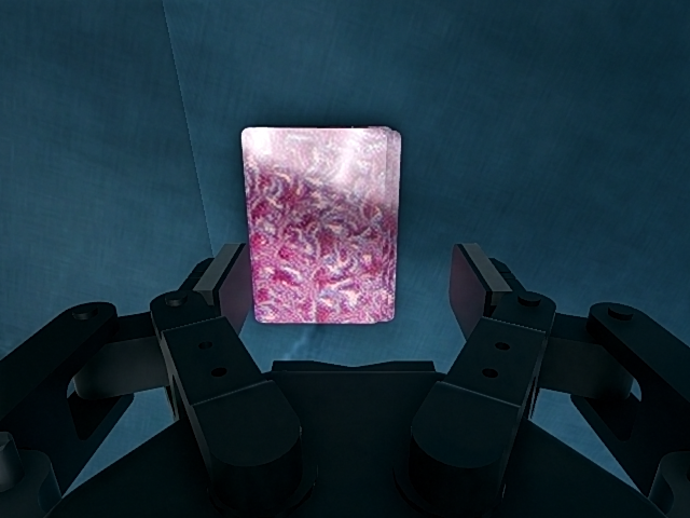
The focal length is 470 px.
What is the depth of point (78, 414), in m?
0.103
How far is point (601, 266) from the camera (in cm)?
21.2
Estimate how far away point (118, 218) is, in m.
0.203
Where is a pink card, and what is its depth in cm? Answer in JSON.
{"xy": [388, 194], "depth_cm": 19.5}
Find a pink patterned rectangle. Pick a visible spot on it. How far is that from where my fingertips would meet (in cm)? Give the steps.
Where the fingertips would meet: pixel (350, 271), depth ≈ 15.6 cm
Pink patterned rectangle: pixel (327, 269), depth ≈ 20.5 cm
Forward = object depth - fingertip depth = 20.5 - 15.6 = 4.9 cm
Right of the fingertips ≈ -1.0 cm
Down from the fingertips ≈ 0.1 cm
Total distance = √(forward² + right² + down²) = √(4.9² + (-1.0)² + 0.1²) = 5.0 cm
